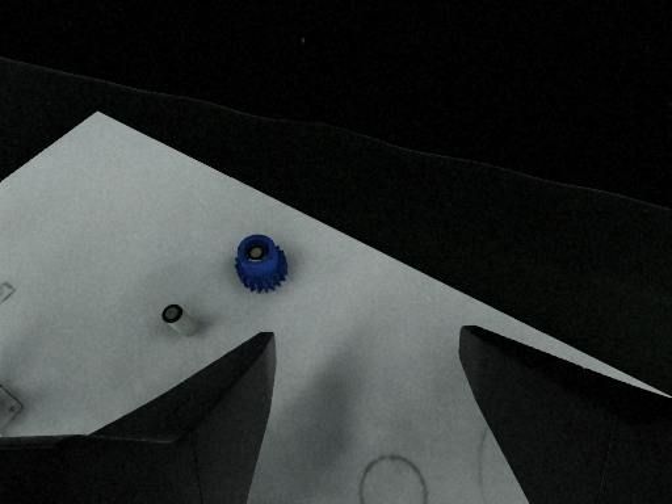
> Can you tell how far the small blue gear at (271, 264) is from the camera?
I'd estimate 15.2 cm.
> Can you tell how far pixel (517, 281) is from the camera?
I'd estimate 17.3 cm.
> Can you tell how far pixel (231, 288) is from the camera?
I'd estimate 16.5 cm.
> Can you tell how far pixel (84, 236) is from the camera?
I'd estimate 17.8 cm.
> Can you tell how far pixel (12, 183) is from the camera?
I'd estimate 19.5 cm.
